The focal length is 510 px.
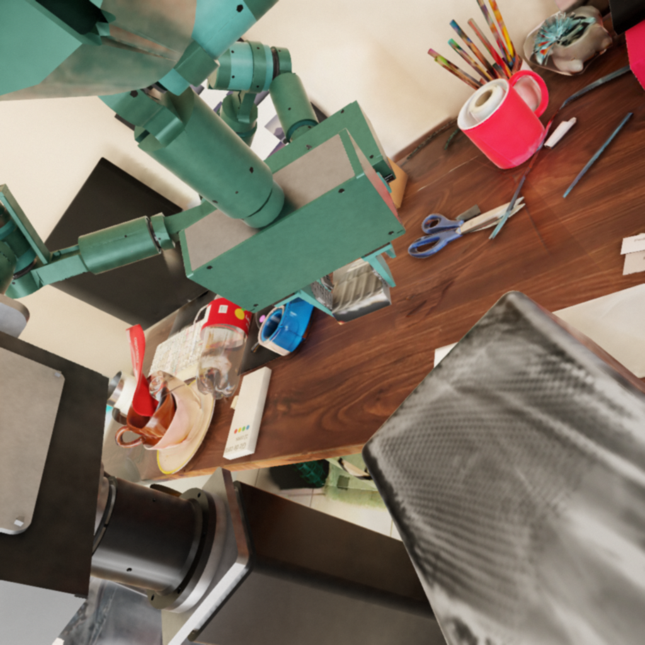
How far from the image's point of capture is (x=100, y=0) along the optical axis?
8.5 centimetres

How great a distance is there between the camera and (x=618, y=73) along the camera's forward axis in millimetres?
661

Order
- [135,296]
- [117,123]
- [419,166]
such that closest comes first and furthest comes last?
[419,166] < [117,123] < [135,296]

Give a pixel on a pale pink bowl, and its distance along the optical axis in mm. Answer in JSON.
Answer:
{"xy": [184, 419], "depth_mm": 1103}

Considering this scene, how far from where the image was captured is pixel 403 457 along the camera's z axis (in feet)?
0.81

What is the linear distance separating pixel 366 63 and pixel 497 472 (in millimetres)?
828

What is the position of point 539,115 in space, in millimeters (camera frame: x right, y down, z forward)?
(310, -295, 732)

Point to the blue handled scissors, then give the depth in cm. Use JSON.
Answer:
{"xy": [477, 225], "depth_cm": 73.5}

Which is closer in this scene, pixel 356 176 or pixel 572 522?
pixel 572 522

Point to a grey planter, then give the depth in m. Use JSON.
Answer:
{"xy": [565, 47], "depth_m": 0.695}

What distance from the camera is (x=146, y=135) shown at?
0.947 feet

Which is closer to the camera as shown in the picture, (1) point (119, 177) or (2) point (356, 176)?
(2) point (356, 176)

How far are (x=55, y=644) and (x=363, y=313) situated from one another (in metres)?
1.07

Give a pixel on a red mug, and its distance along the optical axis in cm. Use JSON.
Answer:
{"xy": [509, 125], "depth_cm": 69.2}

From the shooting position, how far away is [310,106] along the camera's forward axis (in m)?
0.61

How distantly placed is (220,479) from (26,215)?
1.14 m

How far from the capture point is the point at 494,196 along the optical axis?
0.75 m

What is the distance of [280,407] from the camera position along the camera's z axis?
36.58 inches

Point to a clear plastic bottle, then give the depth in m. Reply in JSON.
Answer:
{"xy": [228, 325], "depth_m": 1.124}

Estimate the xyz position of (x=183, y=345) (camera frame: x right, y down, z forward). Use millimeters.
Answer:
(-387, 64, 1429)

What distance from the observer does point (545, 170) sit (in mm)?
692

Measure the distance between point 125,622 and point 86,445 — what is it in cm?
80.7
